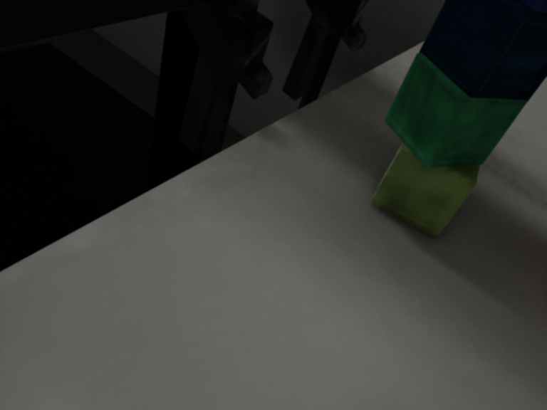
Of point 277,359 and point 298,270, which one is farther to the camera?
point 298,270

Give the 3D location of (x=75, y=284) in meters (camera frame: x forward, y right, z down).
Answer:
(0.234, -0.101, 0.040)

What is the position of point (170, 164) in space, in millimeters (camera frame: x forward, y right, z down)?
(643, -143, -56)

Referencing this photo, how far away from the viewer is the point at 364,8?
18.97 inches

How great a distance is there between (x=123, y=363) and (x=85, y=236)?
79 mm

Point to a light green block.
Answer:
(446, 188)

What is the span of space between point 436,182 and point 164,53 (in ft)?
1.229

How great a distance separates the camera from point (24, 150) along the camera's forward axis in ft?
2.775

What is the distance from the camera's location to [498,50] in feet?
0.816

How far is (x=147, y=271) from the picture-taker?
0.825ft

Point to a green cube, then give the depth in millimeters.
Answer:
[421,103], 299 millimeters

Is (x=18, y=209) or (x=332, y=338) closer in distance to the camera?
(x=332, y=338)

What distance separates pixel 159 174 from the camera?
0.667 metres

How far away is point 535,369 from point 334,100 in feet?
0.924

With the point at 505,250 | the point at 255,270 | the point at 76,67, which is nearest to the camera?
the point at 255,270

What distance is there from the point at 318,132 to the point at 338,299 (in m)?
0.173

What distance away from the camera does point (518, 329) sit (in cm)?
29.7

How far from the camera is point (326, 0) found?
1.577 ft

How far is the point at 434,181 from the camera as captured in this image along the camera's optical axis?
1.036 ft
